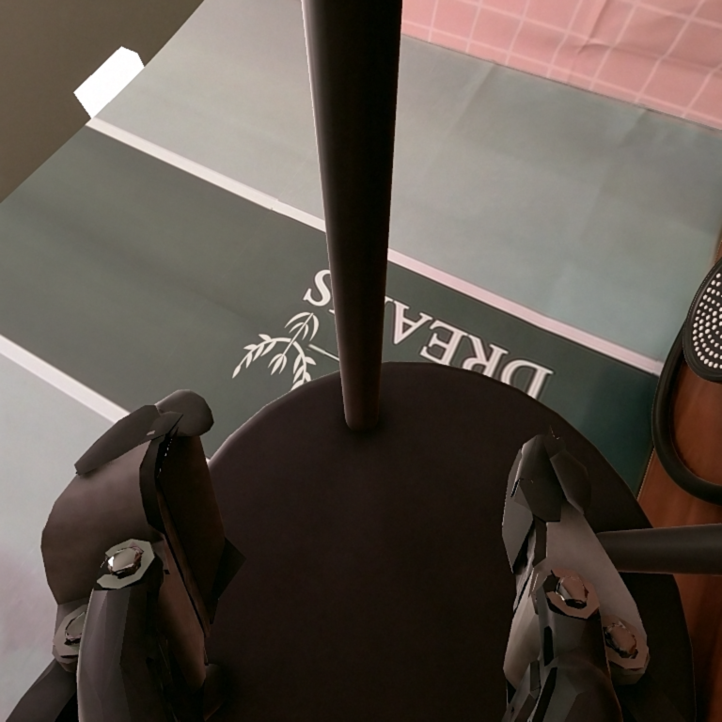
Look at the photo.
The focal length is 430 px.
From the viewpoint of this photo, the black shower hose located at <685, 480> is 0.33 m away.
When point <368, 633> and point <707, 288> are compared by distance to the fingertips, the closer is point <368, 633>.
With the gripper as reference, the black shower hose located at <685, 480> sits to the right.
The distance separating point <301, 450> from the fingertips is 0.16 m.
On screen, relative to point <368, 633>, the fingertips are higher.
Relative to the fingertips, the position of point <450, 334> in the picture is higher.
